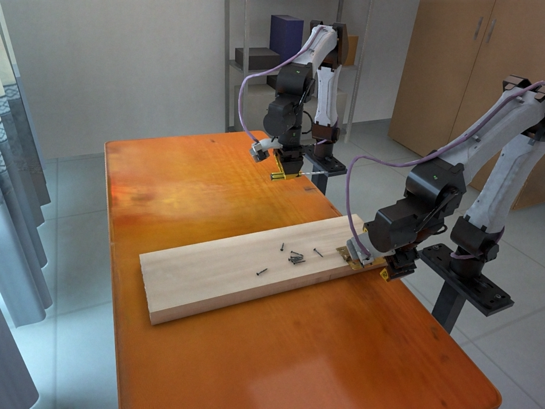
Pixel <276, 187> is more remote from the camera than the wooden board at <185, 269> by 0.38 meters.
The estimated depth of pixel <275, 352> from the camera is 0.69 meters.
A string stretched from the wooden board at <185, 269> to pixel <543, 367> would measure 1.59 meters.
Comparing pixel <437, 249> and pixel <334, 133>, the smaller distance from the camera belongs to pixel <437, 249>.
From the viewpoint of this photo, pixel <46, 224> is 2.20 meters away.
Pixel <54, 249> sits 2.02 meters from the camera.
